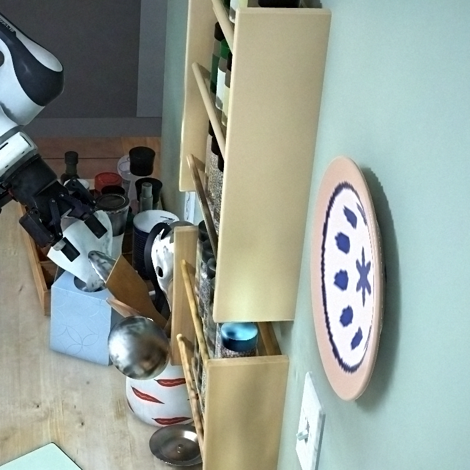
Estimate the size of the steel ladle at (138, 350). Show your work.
True size ≈ 9.5 cm
Edge pixels: (138, 315), (138, 380)
Apparent size = 380 − 315 = 65 px
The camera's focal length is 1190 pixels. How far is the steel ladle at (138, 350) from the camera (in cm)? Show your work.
Distance from the camera = focal length × true size / apparent size = 1190 × 9.5 / 65 = 173.9 cm
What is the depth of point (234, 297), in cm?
133.4
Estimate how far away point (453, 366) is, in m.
0.863
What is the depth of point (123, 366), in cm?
169.9
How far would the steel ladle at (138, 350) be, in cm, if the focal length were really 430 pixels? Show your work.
Distance from the camera = focal length × true size / apparent size = 430 × 9.5 / 65 = 62.8 cm
